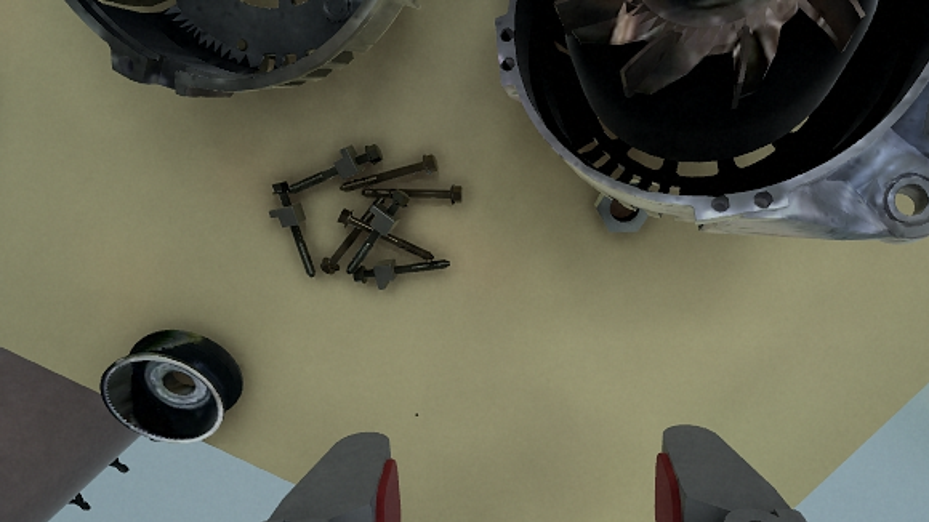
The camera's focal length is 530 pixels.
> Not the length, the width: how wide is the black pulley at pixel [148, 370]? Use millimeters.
About 57 mm
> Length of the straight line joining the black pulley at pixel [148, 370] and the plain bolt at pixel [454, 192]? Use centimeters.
About 19.5 cm
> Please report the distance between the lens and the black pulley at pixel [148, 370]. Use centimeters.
About 28.9 cm
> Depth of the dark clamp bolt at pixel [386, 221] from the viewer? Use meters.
About 0.256 m
